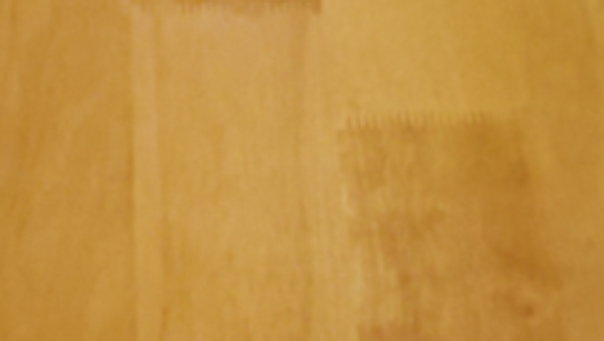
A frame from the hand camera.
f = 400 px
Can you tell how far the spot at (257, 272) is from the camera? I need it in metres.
Relative to the camera, the spot at (257, 272) sits at a depth of 0.140 metres.
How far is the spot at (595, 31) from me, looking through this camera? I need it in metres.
The distance between the lens and the spot at (595, 31) is 0.216 metres.
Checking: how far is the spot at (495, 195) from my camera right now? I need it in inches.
Measured from the camera, the spot at (495, 195) is 7.0 inches away.
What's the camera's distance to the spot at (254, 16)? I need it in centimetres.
The z-distance from the camera to the spot at (254, 16) is 17.2 centimetres.
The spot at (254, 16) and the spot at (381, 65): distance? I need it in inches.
The spot at (381, 65) lies at a distance from the spot at (254, 16) of about 2.1 inches.
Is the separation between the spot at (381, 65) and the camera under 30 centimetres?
yep
